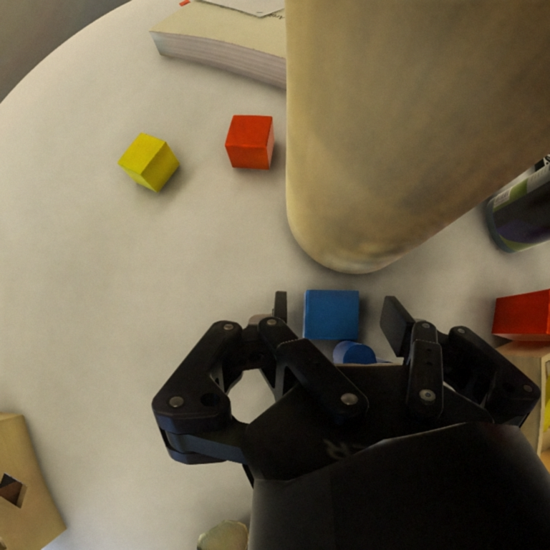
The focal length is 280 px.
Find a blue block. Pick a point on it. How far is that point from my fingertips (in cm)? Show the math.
Where the fingertips would meet: pixel (334, 303), depth ≈ 17.2 cm
Blue block: pixel (342, 321), depth ≈ 16.1 cm
Forward = object depth - fingertip depth = 16.1 - 17.2 = -1.1 cm
Right of the fingertips ≈ 0.3 cm
Down from the fingertips ≈ 0.9 cm
Straight-line distance = sqrt(forward^2 + right^2 + down^2) = sqrt((-1.1)^2 + 0.3^2 + 0.9^2) = 1.5 cm
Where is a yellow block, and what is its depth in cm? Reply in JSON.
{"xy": [147, 164], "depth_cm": 17.2}
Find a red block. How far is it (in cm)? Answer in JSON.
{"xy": [247, 145], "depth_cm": 17.1}
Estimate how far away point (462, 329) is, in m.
0.114
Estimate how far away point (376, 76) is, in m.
0.039
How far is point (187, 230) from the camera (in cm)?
19.4
